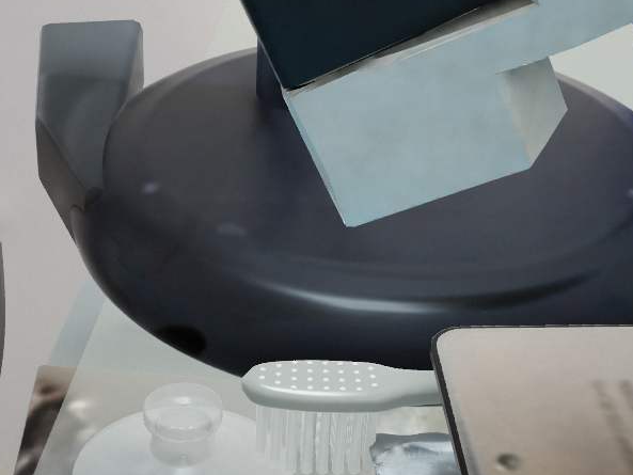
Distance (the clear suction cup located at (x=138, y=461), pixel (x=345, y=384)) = 1.5 in
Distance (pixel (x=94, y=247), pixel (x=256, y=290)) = 1.8 in
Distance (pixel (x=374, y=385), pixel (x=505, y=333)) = 1.0 in
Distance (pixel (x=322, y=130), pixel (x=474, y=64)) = 0.8 in
